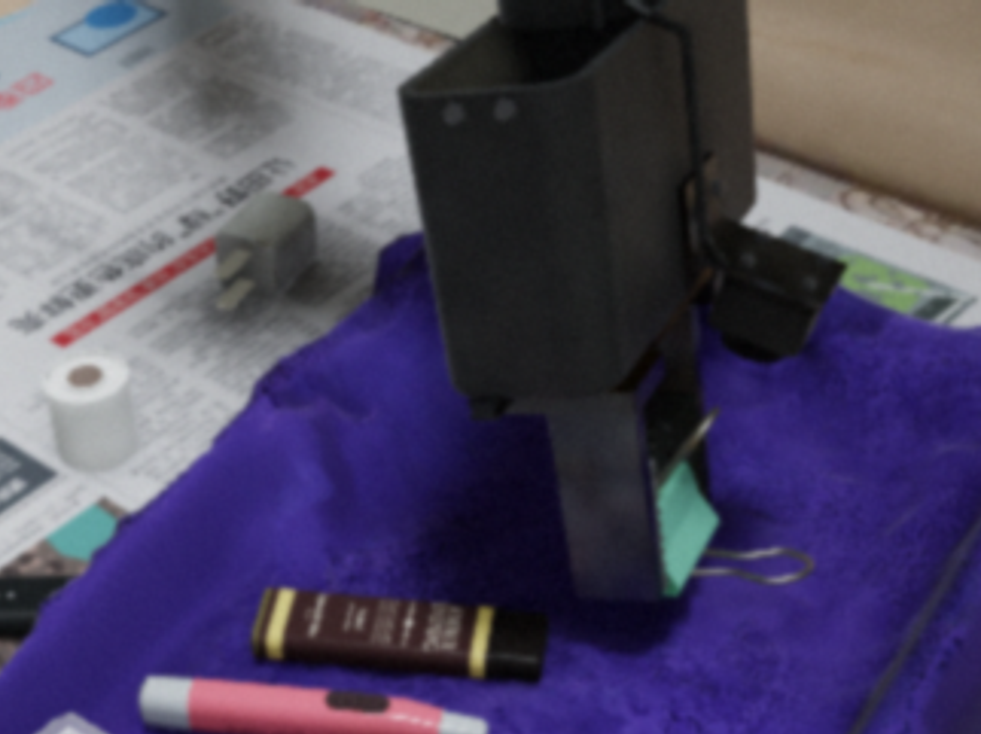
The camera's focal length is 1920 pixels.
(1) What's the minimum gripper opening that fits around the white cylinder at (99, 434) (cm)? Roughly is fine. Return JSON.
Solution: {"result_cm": 3}
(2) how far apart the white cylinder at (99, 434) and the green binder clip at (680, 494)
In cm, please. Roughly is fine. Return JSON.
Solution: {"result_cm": 19}
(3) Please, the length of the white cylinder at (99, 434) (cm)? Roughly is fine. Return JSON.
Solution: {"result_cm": 4}
